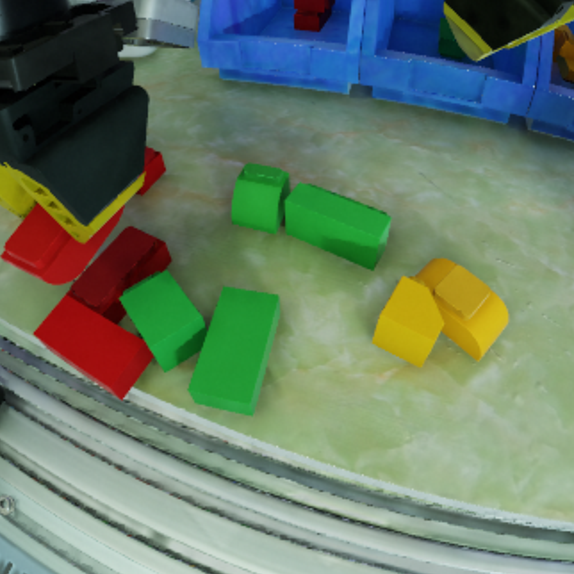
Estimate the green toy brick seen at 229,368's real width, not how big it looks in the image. ~1.3 inches
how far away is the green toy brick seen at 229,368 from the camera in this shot ~8.6 inches
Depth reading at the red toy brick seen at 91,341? ~9.3 inches
